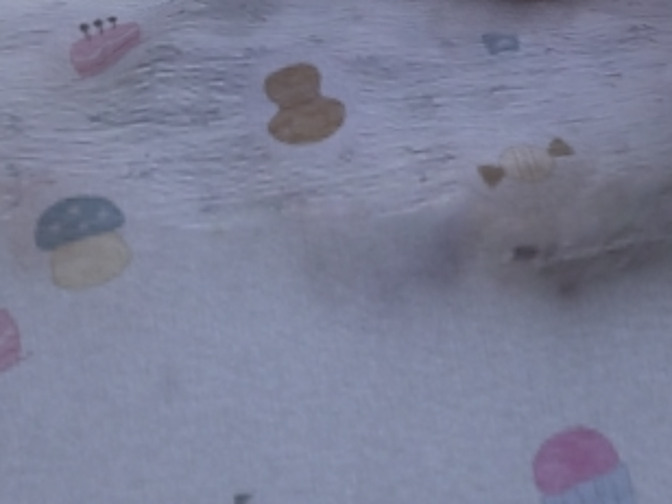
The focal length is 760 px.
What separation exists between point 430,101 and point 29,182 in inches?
4.06

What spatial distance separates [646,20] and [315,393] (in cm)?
14.1

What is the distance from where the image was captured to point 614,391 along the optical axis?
16.2cm

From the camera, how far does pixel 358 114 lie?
20.2 centimetres

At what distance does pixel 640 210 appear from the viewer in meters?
0.172

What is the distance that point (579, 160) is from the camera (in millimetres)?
182

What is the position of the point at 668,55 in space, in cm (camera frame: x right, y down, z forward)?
(9.1, -5.3, 20.2)

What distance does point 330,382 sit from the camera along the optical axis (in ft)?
0.572

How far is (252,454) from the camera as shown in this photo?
170mm

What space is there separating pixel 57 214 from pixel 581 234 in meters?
0.126

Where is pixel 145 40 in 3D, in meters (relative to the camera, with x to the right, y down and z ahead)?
(-0.050, -0.056, 0.218)

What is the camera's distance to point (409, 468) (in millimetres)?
164

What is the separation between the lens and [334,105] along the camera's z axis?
0.669 ft

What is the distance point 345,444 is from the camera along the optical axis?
16.8cm

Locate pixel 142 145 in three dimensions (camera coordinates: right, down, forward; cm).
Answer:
(-4.9, -2.7, 20.6)

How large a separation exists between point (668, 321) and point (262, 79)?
0.400ft
